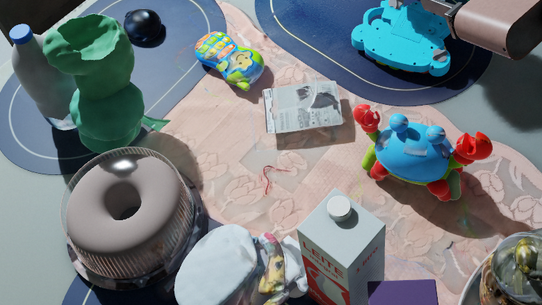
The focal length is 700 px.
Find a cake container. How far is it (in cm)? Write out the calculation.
Pixel: (115, 197)
Opposite edges: (72, 248), (181, 176)
Apparent size = √((181 - 72)² + (248 - 176)²) = 131 px
Actual size ≈ 16.9 cm
Distance = focal length · actual size / apparent size = 700 · 16.9 / 131 = 90.3 cm
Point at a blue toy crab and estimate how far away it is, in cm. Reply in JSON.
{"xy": [415, 156], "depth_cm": 95.2}
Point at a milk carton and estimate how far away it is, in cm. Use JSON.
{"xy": [336, 245], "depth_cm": 77.7}
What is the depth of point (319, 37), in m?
1.223
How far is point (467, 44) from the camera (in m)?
1.184
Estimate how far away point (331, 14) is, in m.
1.255
